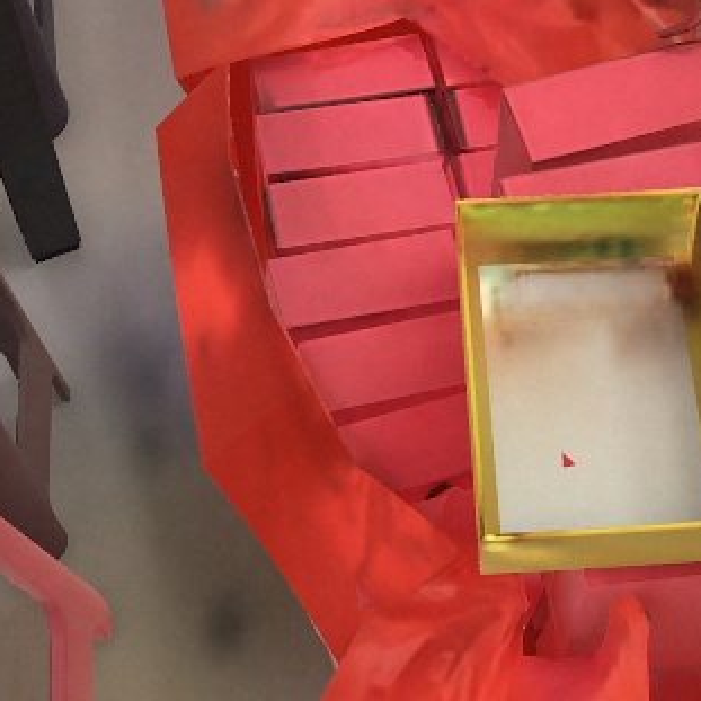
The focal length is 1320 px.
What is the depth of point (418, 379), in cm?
83.8
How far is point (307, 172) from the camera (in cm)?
92.0
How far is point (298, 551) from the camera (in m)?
0.794
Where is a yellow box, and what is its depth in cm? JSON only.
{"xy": [632, 352], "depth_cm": 64.8}
